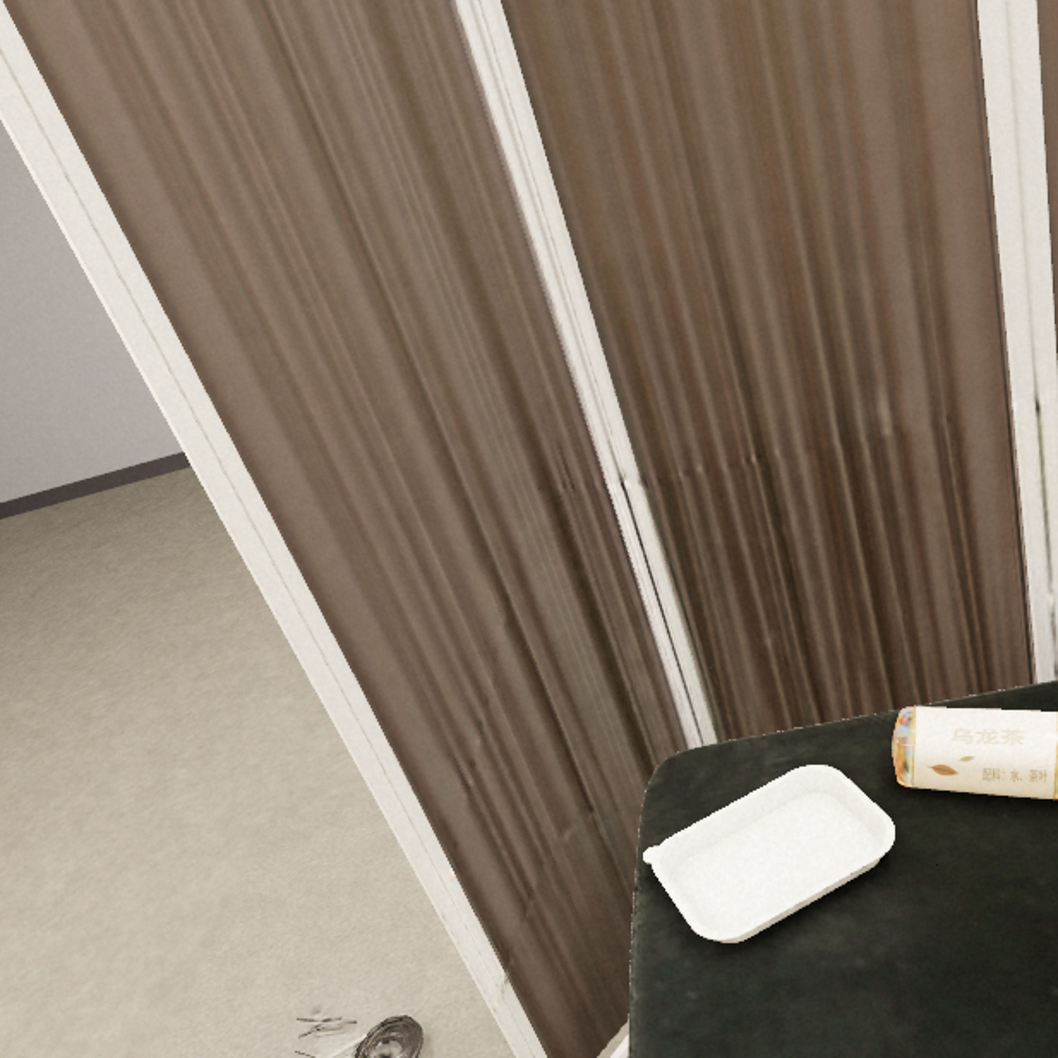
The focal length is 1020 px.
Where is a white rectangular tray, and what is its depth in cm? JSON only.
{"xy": [757, 887], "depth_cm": 87.1}
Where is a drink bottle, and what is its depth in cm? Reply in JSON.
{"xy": [1012, 753], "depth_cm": 83.8}
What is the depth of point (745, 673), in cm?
148.2
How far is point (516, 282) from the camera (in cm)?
113.6
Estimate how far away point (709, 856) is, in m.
0.916
